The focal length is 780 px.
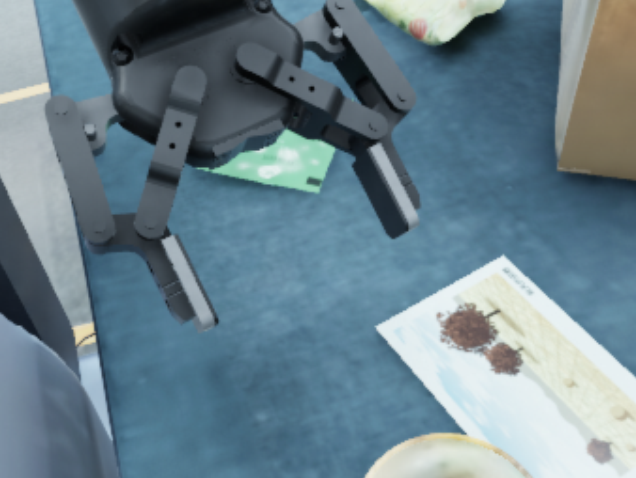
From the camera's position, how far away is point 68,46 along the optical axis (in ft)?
2.097

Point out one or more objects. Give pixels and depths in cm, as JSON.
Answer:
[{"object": "picture card", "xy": [499, 364], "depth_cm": 41.7}, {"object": "yellow packet", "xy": [433, 14], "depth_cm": 60.2}]

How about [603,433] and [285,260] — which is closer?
[603,433]

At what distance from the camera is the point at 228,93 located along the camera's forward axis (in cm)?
31.2

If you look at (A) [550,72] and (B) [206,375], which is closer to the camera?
(B) [206,375]

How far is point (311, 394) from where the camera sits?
41.2 cm

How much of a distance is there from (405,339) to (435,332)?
1.7 centimetres

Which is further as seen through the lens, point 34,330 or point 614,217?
point 34,330

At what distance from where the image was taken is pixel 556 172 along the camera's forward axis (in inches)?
20.28

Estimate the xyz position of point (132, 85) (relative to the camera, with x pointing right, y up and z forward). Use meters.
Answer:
(-0.072, 0.060, 0.303)

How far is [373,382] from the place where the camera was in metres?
0.415

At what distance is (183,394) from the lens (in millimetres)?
415

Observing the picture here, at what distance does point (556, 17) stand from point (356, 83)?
1.151 feet

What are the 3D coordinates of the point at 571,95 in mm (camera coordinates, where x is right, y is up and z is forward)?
(154, 88, 484)

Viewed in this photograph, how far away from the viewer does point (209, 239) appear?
1.602 ft

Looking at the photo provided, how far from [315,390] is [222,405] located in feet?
0.162

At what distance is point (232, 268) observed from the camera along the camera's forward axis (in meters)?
0.472

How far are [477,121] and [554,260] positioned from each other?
0.433ft
